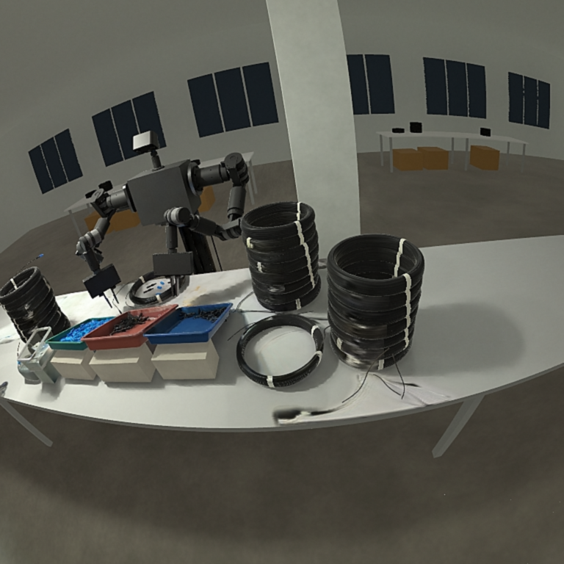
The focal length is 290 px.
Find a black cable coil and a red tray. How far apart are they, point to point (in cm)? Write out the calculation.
Black cable coil: at (244, 368), depth: about 79.6 cm
Red tray: at (135, 339), depth: about 79.4 cm
Gap in the image plane: about 34.8 cm
Depth gap = 79.6 - 79.4 = 0.2 cm
Distance = sqrt(gap in the image plane^2 + depth gap^2) = sqrt(34.8^2 + 0.2^2) = 34.8 cm
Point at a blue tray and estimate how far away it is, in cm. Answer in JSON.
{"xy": [158, 335], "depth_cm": 78.6}
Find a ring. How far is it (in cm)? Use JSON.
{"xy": [296, 275], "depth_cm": 93.6}
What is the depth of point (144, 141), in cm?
107.4
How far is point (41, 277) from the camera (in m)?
0.96
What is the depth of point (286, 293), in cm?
98.1
